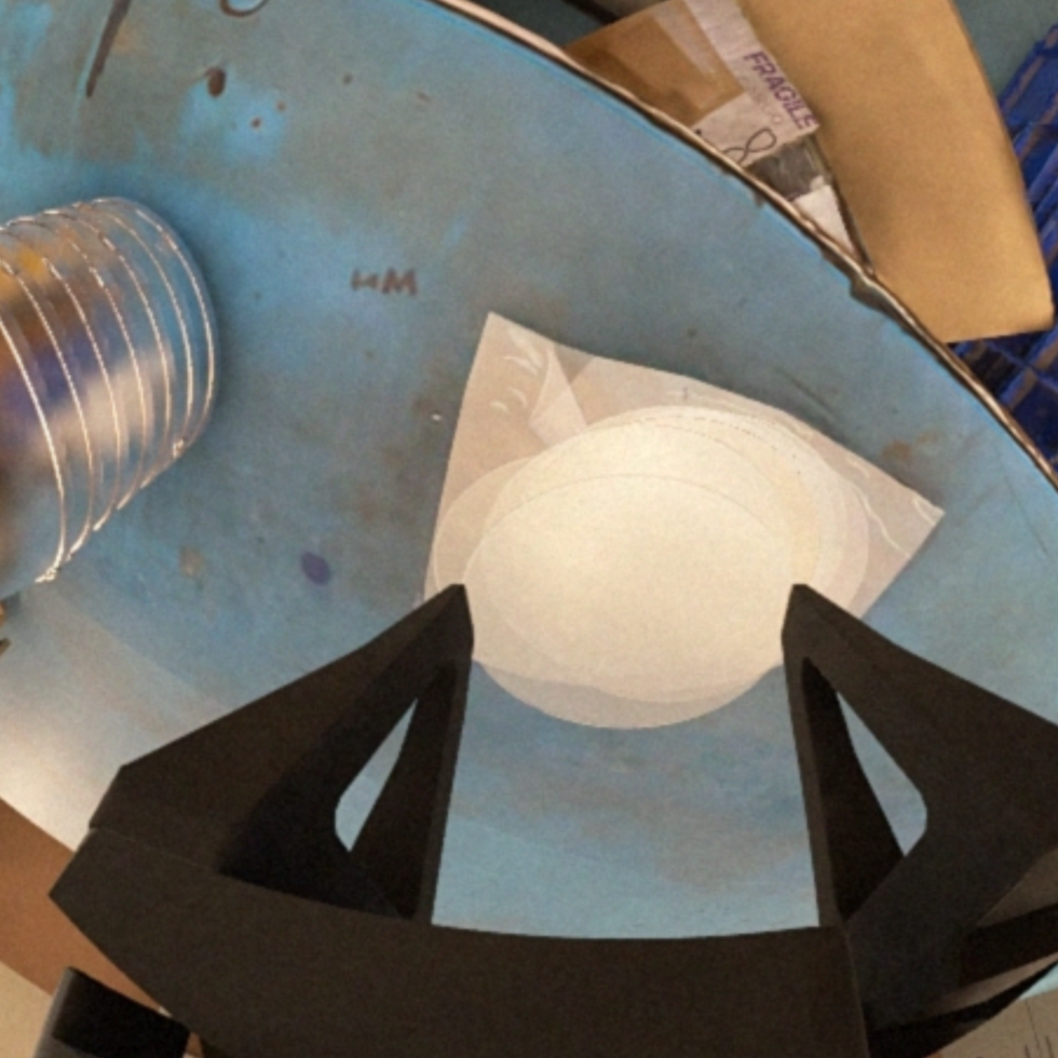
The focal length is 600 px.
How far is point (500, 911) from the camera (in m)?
0.262
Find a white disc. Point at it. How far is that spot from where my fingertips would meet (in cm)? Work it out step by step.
Where the fingertips would meet: pixel (628, 611), depth ≈ 11.5 cm
White disc: pixel (650, 634), depth ≈ 11.7 cm
Ahead = object depth - fingertip depth = 11.7 - 11.5 = 0.2 cm
Right of the fingertips ≈ 0.5 cm
Down from the fingertips ≈ 0.5 cm
Distance = √(ahead² + right² + down²) = √(0.2² + 0.5² + 0.5²) = 0.7 cm
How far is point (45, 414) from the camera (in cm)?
6.5
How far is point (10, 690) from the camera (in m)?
0.207
